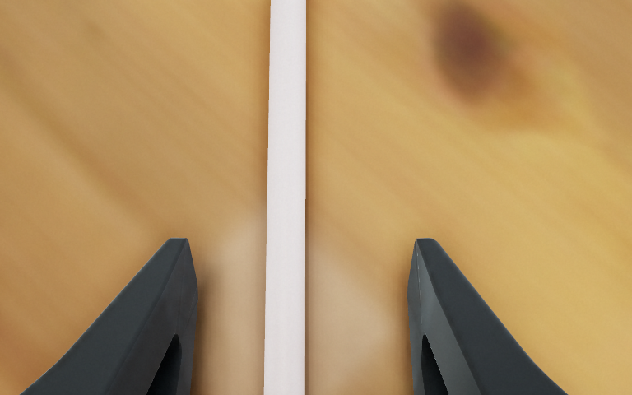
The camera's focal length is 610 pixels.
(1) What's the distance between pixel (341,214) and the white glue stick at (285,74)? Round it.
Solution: 3cm.
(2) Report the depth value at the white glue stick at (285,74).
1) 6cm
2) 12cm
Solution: 2)
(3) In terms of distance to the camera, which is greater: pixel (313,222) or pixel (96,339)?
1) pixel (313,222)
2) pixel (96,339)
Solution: 1)
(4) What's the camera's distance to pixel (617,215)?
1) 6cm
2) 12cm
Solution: 2)
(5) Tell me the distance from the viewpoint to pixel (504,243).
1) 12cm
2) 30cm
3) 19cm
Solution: 1)
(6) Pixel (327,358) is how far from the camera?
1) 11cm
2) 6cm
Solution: 1)
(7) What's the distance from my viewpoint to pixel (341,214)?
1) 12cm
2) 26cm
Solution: 1)
